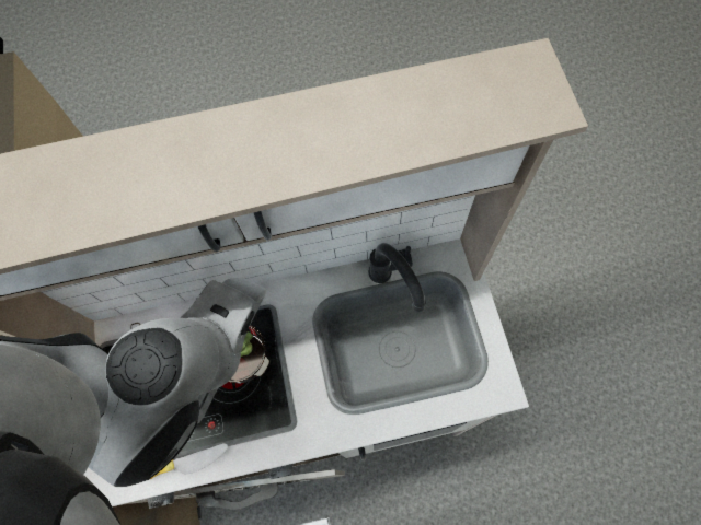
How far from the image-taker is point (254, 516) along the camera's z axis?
4.560 feet

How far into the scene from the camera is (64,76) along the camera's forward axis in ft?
6.283

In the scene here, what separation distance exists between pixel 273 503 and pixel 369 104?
1.198 m

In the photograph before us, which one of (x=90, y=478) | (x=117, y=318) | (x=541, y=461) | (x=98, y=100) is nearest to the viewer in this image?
(x=90, y=478)

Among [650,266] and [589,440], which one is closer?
[589,440]

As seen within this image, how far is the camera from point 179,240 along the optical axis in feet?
1.823

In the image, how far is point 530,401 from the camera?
57.54 inches

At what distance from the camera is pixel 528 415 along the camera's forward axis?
1450 millimetres

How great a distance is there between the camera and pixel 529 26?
1907 millimetres

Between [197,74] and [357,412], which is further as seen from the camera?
[197,74]

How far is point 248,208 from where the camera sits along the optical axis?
0.452 m

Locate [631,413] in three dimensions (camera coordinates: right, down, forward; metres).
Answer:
(0.726, 0.392, 1.440)

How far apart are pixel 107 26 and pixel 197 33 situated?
331 millimetres

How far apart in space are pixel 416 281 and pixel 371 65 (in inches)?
52.66

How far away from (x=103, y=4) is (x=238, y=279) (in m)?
1.786

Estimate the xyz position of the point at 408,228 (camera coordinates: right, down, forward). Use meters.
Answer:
(0.084, -0.050, 0.815)

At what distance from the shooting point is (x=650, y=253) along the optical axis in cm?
159.6
